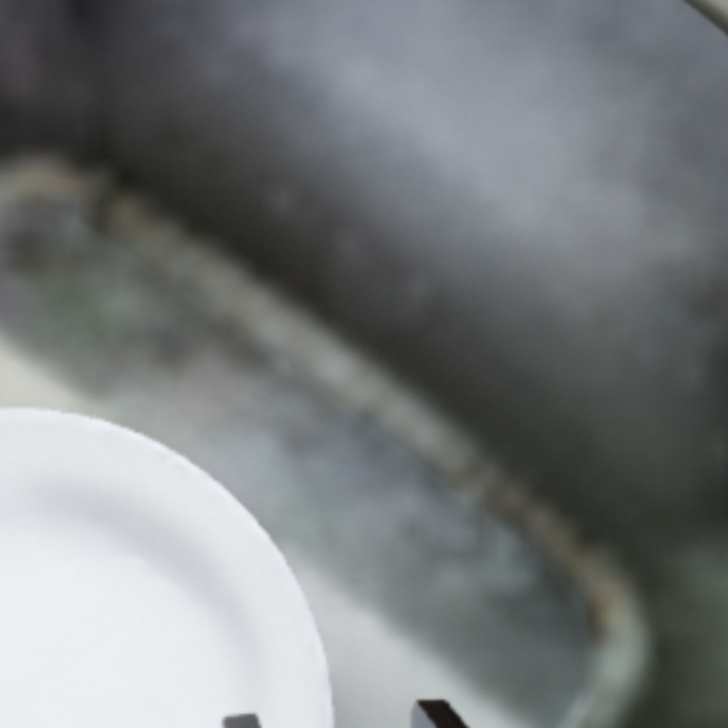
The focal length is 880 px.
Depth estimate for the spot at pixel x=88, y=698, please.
Seen from the camera, the spot at pixel x=88, y=698 lies at a depth of 8.8 inches.
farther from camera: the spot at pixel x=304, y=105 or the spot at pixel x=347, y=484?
Between the spot at pixel x=304, y=105 and the spot at pixel x=347, y=484, the greater distance from the camera belongs to the spot at pixel x=347, y=484.
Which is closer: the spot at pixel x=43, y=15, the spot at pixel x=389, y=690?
When the spot at pixel x=43, y=15 and the spot at pixel x=389, y=690 are compared by distance to the camera, the closer is the spot at pixel x=43, y=15.
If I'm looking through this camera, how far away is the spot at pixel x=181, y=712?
From the lens, the spot at pixel x=181, y=712 is about 8.9 inches away.
